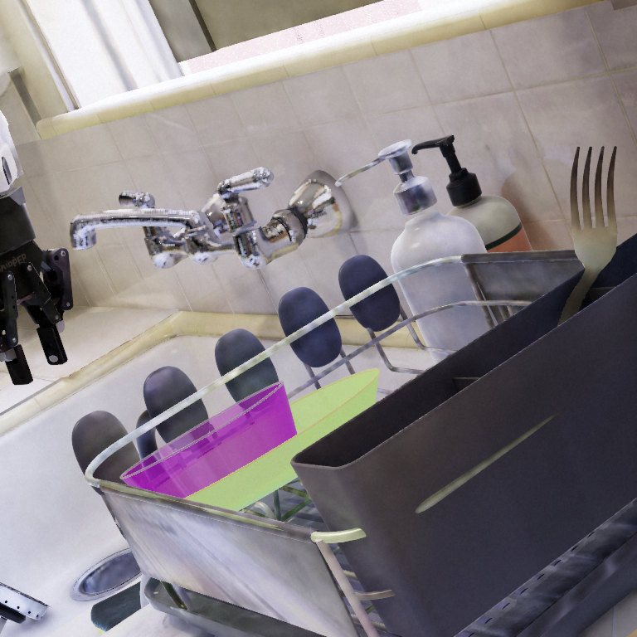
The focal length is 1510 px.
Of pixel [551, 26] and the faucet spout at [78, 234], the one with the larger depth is the faucet spout at [78, 234].
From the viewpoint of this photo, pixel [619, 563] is 76.2 cm away.
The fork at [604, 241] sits 82.1 cm from the camera.
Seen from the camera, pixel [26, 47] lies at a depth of 190.3 cm.
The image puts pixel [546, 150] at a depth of 115.0 cm.
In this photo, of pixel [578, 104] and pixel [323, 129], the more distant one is pixel [323, 129].
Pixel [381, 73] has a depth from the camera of 127.5 cm.
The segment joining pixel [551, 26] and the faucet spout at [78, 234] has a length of 64.3 cm.
